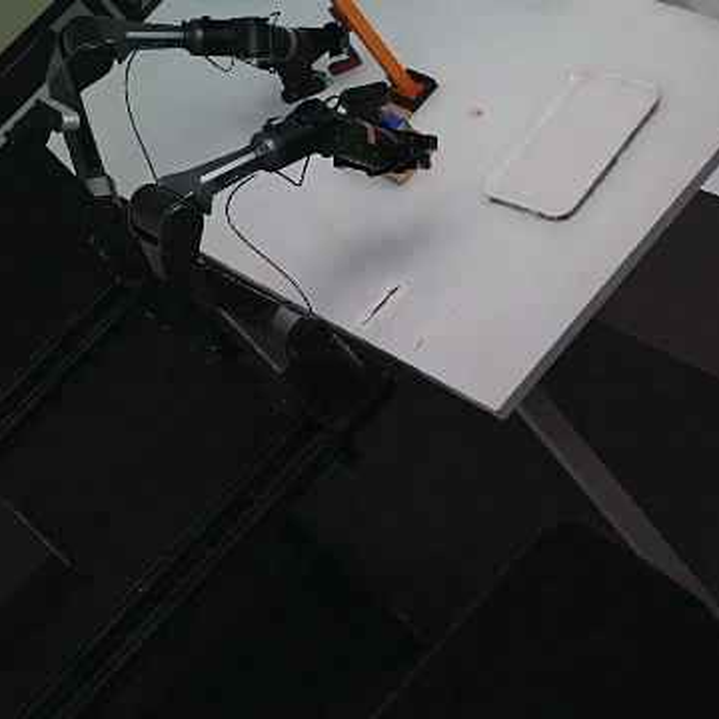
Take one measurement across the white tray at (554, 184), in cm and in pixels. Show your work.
Physical size: about 25.5 cm
Edge pixels: (520, 205), (621, 76)
Apparent size = sqrt((621 - 520)^2 + (205 - 76)^2) = 164 px
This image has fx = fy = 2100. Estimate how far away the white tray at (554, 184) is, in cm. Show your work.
Depth = focal length * physical size / apparent size = 2100 * 25.5 / 164 = 326.5 cm
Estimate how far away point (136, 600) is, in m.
2.950
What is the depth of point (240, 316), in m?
2.831
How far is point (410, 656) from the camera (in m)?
3.329
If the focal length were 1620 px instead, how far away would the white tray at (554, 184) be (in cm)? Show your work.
Depth = focal length * physical size / apparent size = 1620 * 25.5 / 164 = 251.9 cm
